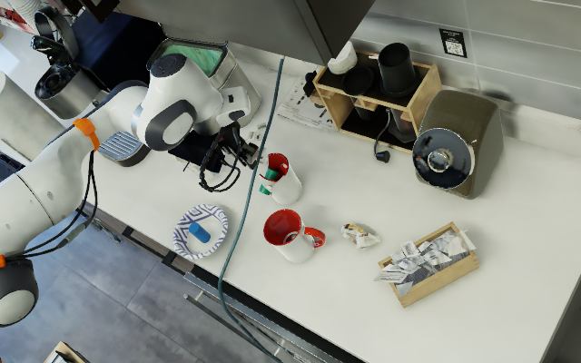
How far away from the viewer does the patterned paper bowl at 191,246 sit? Report lengths in m.
1.51 m.

How far away from the viewer does the point at 160,208 sit? Report lengths in m.
1.62 m.

Say the depth of the drip tray at 134,161. Report lengths in m.
1.72 m.

Can you tell how far the olive-brown jar at 486,118 is from the camera? Report lengths in m.
1.17 m.

